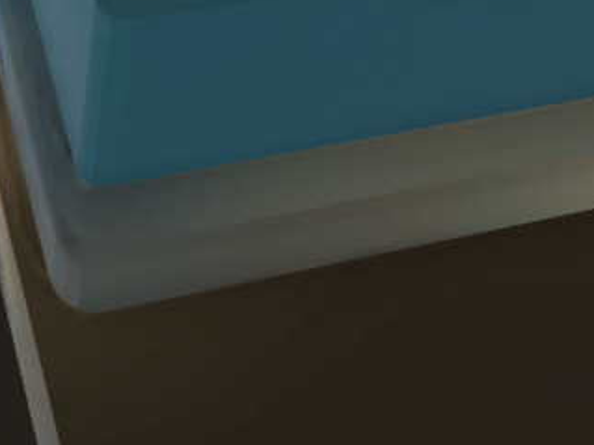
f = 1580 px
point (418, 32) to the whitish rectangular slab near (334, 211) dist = 9.8 cm
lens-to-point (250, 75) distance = 60.5 cm
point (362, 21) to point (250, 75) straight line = 4.8 cm
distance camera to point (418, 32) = 61.2 cm
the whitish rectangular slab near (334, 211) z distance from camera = 67.4 cm
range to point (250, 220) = 66.2 cm
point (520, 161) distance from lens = 69.6 cm
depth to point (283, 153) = 67.4 cm
